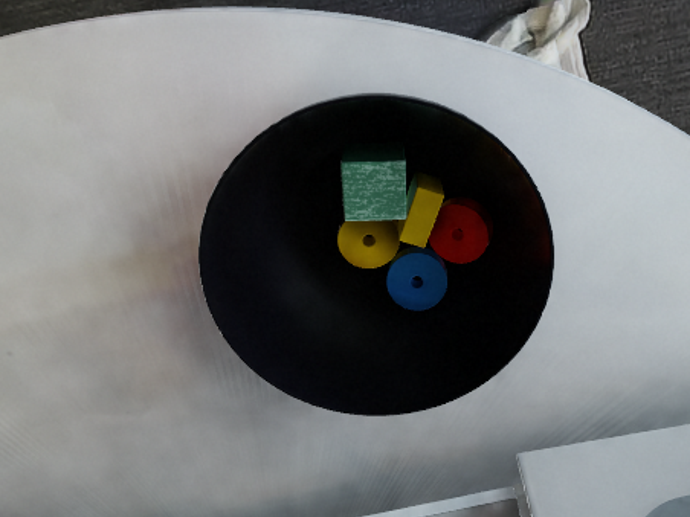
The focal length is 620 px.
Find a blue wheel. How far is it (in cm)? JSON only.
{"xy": [428, 258], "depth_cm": 35.4}
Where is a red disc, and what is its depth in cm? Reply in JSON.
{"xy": [467, 238], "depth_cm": 34.3}
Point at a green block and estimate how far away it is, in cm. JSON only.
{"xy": [385, 166], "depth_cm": 31.3}
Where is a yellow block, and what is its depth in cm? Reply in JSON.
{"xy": [420, 218], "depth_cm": 33.0}
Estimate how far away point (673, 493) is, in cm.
30.5
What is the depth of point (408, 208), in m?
0.333
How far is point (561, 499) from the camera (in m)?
0.315
